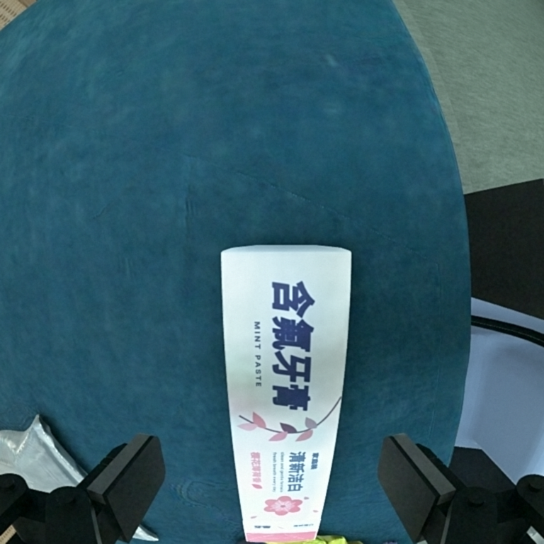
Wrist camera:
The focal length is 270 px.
quick q: the toothpaste box seen at (292, 360) under 23 cm from the cam?
Answer:
yes
Which one's nearer, the surface at (199, 11) or the surface at (543, 287)?
Answer:
The surface at (199, 11) is closer to the camera.
what's the real distance the surface at (199, 11) to the toothpaste box seen at (292, 360)
Answer:
Close to 24.8 cm.
Depth reading at the surface at (406, 210)?
Answer:
14.8 cm or so.
How distant is the surface at (257, 377) from the surface at (117, 357)?
Answer:
11.0 cm or so.
Range to the surface at (69, 366)?
Answer:
It's roughly 15.9 cm from the lens.
